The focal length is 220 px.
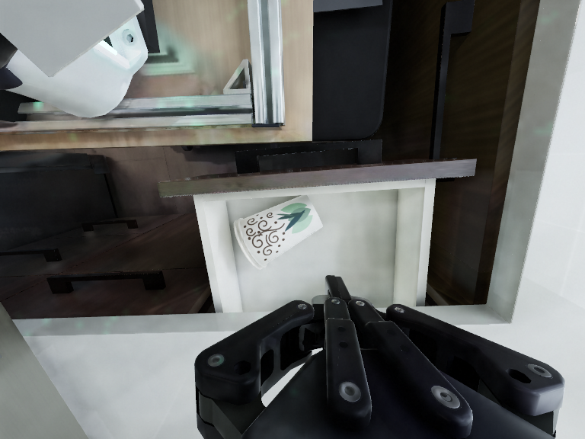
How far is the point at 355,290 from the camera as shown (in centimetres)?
42.4

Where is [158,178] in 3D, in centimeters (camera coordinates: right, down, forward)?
(-67.1, -20.5, 111.8)

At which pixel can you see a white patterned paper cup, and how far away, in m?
(279, 232), 0.324 m

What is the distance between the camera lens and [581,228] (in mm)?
227

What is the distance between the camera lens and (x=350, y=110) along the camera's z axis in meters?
0.350

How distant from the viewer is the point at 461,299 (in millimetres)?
319

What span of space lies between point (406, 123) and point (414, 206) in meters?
0.245

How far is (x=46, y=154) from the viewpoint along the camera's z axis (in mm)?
841

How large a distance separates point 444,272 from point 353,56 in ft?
1.202

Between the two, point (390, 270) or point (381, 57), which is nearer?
point (381, 57)

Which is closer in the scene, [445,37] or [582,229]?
[582,229]

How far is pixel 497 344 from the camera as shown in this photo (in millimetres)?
88

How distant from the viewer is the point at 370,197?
0.377 meters

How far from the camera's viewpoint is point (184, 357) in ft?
0.984

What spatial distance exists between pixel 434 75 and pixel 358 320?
1.401 feet

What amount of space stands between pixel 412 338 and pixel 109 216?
1.376 metres

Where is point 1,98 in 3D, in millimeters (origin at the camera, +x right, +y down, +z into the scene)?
(-378, -157, 290)

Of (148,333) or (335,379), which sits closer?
(335,379)
